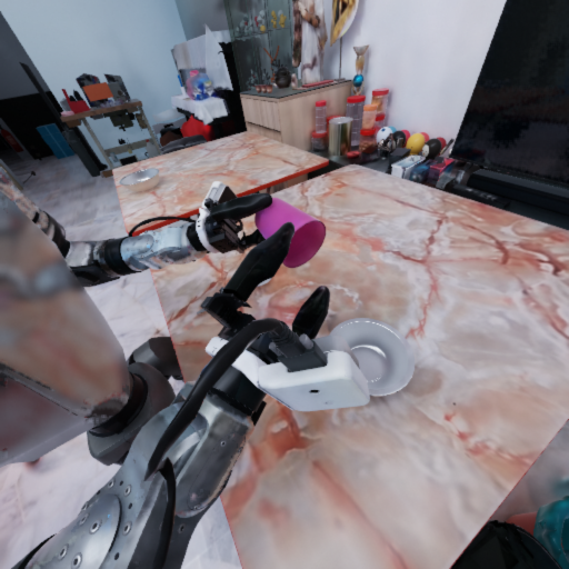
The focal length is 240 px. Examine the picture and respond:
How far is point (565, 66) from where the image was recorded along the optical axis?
764 millimetres

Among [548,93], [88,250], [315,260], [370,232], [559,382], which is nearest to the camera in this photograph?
[559,382]

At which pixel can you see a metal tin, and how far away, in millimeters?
[343,137], 1459 millimeters

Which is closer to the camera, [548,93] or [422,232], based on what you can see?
[422,232]

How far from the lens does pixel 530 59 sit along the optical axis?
81.9 cm

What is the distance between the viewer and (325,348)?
13.7cm

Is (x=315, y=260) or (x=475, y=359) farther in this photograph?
(x=315, y=260)

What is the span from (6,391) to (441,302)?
0.578m

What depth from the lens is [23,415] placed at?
0.196 m

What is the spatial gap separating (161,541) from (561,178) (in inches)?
55.28

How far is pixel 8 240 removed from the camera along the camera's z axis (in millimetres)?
187

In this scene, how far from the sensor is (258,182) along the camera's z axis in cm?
98.7

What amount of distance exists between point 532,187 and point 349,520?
125.1 centimetres

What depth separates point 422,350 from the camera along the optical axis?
392 millimetres

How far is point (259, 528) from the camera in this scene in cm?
27.0

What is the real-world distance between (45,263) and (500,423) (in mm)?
543

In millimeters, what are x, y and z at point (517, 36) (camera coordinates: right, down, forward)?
(804, -858, 823)

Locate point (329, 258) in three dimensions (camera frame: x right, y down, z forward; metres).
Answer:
(0.111, -0.064, 0.586)
